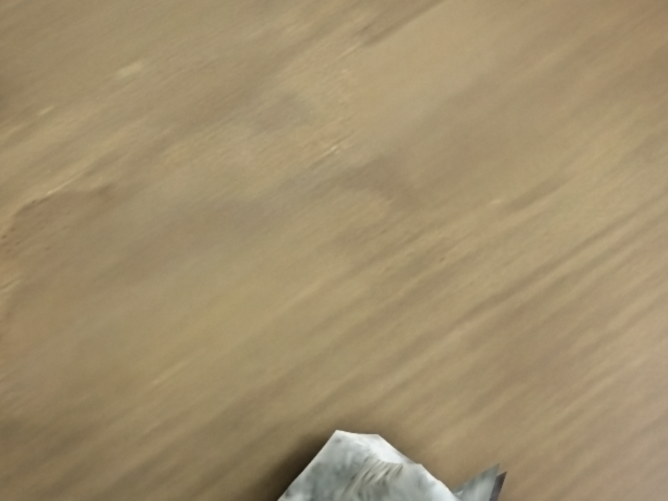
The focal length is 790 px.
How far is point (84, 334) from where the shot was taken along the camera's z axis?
0.624 ft

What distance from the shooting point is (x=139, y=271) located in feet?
0.642

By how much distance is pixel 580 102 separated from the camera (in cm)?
21.4

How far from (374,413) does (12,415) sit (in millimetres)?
85

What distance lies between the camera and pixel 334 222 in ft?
0.660

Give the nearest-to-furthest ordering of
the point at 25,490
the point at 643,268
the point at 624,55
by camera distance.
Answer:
the point at 25,490 → the point at 643,268 → the point at 624,55

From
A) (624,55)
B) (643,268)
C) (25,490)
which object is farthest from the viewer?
(624,55)

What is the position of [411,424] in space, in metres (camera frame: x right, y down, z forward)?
(0.018, 0.041, 0.185)

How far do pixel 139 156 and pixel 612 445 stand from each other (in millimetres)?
138

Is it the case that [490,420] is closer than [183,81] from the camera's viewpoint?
Yes

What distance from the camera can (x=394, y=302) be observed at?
0.195m

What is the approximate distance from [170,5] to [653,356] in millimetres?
159

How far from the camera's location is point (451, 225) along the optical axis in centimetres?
20.2

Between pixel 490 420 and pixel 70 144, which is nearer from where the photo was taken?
pixel 490 420

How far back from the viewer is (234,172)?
8.08 inches

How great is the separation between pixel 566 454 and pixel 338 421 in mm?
54

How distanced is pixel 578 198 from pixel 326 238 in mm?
67

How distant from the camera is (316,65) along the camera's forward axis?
0.217 metres

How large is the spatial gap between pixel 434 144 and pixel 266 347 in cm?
7.0

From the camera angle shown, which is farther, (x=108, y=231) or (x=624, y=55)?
(x=624, y=55)

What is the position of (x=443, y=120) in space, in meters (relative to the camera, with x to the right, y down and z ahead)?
(0.029, -0.035, 0.212)

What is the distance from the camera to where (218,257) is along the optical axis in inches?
7.77

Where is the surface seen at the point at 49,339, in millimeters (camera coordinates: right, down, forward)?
(-69, 22, 190)
